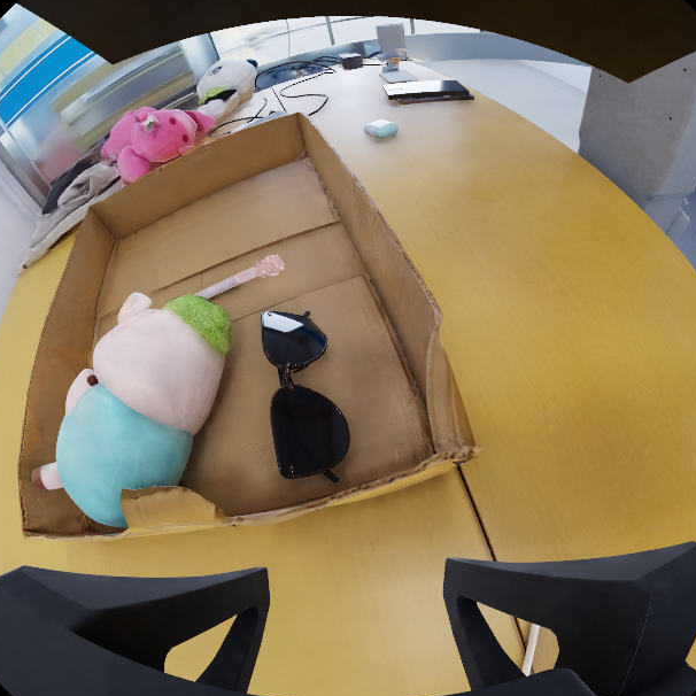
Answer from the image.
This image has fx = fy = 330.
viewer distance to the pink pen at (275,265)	0.309 m
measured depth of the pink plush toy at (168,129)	0.493 m
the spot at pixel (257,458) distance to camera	0.233 m
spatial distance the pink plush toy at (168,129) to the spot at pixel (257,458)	0.644 m
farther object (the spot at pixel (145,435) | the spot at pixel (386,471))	The spot at pixel (386,471)
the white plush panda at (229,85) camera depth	0.590 m
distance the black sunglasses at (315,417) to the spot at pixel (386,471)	0.061 m
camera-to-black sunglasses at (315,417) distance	0.221 m
